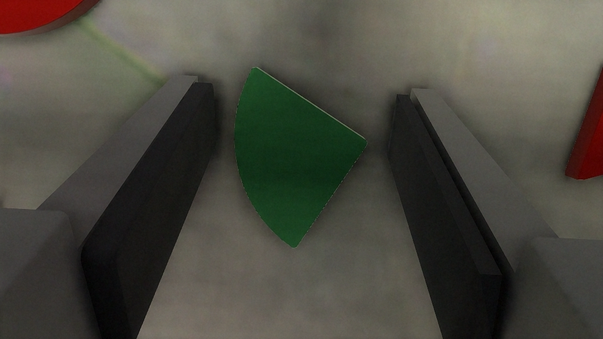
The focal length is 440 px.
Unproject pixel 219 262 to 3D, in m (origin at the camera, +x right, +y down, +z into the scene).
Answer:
(-0.017, 0.019, 0.090)

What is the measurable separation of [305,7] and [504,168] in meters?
0.05

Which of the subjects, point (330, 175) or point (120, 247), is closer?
point (120, 247)

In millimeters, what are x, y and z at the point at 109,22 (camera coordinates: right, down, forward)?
(-36, -27, 81)

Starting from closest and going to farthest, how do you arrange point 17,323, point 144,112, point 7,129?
point 17,323
point 144,112
point 7,129

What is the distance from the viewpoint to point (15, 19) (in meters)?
0.08

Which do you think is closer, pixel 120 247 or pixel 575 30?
pixel 120 247

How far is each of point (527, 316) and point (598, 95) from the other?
6.3cm

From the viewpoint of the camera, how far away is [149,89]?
8.3 centimetres

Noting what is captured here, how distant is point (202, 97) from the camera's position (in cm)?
7.0

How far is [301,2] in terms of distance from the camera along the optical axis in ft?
0.26

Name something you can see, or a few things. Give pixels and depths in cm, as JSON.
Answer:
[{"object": "dark green quarter circle", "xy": [288, 134], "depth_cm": 7.9}]

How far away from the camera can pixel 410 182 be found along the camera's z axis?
6.4 centimetres

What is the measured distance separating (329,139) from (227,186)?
0.02m

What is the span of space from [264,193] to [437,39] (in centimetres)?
4.3

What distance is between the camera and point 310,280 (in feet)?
0.30

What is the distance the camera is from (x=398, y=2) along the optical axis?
80 mm

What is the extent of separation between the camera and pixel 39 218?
35mm
